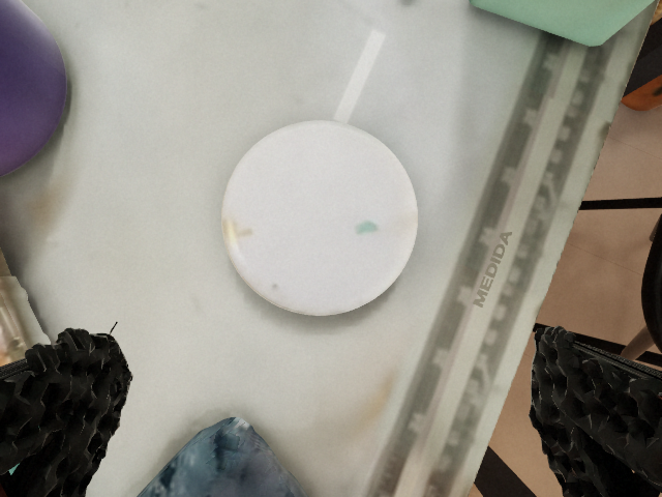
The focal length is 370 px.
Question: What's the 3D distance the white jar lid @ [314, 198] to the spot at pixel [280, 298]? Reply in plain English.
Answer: That's roughly 36 mm.

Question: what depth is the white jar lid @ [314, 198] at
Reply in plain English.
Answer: The depth is 128 mm.

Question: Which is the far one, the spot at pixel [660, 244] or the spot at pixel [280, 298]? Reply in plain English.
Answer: The spot at pixel [660, 244].

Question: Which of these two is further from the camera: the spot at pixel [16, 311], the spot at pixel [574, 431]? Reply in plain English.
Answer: I think the spot at pixel [16, 311].

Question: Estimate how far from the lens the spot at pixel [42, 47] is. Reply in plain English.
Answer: 133 mm.

